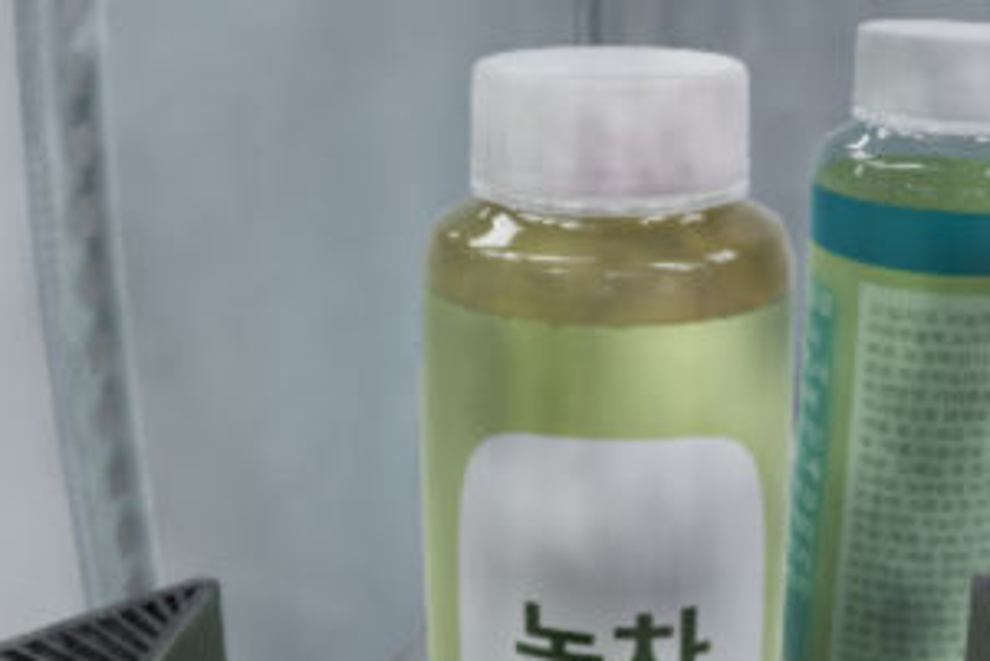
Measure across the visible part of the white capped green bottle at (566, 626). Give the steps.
True span: about 5.4 cm
Endpoints: (428, 626), (782, 626)
Apparent span = 782 - 428 = 354 px
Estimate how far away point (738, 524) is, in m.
0.176
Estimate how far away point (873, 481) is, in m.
0.245
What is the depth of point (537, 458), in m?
0.170
